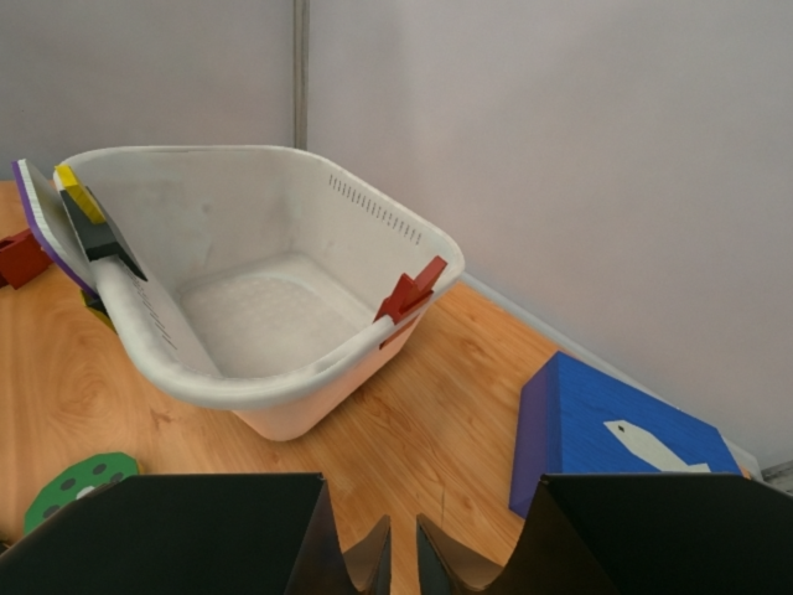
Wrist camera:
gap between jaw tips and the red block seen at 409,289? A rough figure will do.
About 11 cm
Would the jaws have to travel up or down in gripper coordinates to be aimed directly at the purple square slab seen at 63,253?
Up
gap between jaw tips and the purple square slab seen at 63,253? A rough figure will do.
About 20 cm
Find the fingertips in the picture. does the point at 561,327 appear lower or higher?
Higher
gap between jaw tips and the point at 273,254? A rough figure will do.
About 43 cm
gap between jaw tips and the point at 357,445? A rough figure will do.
About 17 cm
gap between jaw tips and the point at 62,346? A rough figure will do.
About 38 cm
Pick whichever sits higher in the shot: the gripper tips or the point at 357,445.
The point at 357,445
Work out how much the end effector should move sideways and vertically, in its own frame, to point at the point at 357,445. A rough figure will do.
Left 4 cm, then down 9 cm
